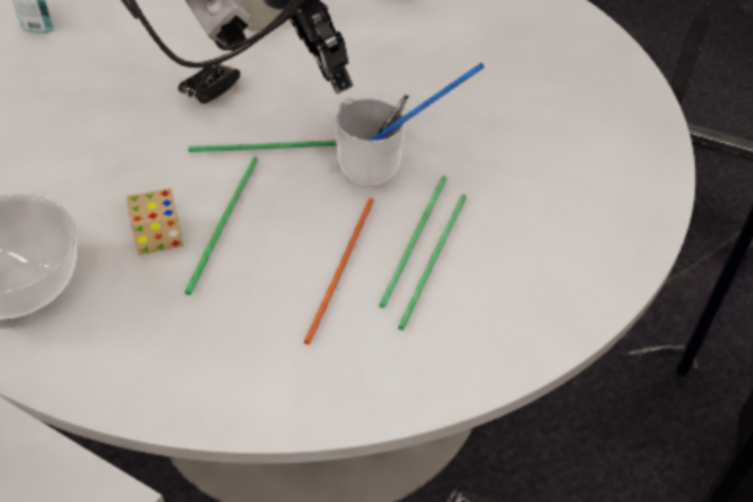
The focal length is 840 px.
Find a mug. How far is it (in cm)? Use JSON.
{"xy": [355, 134], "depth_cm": 118.4}
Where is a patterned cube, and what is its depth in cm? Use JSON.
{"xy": [159, 206], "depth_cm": 102.7}
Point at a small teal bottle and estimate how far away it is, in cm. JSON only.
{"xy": [32, 2], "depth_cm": 129.6}
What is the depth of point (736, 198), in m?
2.36
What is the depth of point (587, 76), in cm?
142.5
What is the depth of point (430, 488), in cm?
163.9
